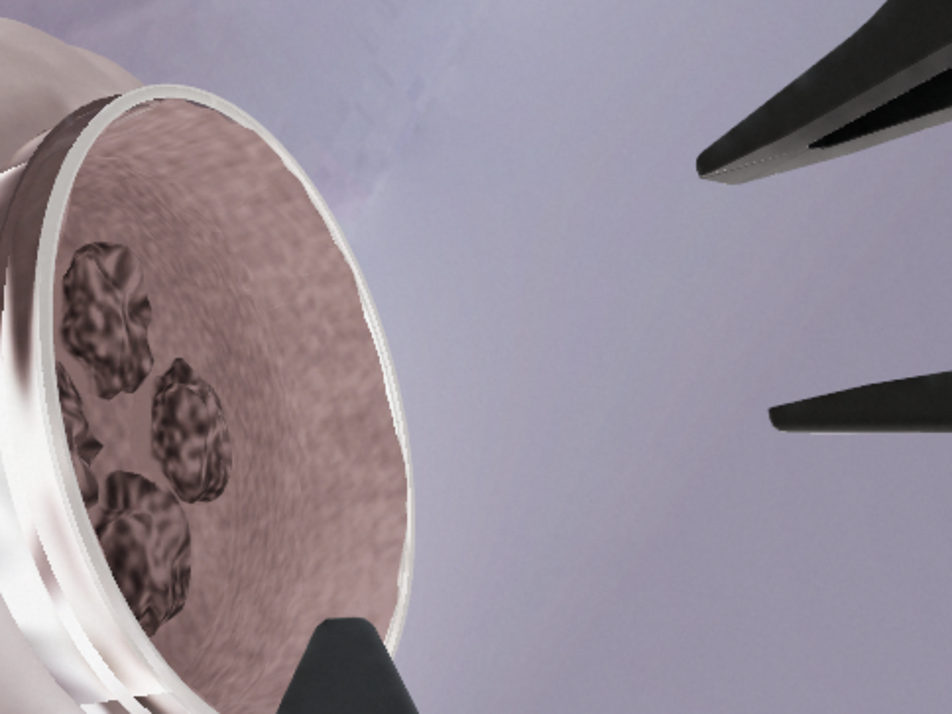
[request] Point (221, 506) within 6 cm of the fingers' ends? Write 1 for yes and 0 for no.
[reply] 0
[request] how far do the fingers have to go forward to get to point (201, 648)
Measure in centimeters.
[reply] 8.0 cm
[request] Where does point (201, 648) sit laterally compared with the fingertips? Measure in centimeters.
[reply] left: 2.4 cm
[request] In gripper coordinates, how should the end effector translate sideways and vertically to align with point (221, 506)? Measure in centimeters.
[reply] left: 2.2 cm; down: 6.4 cm
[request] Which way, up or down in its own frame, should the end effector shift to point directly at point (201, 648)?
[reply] down
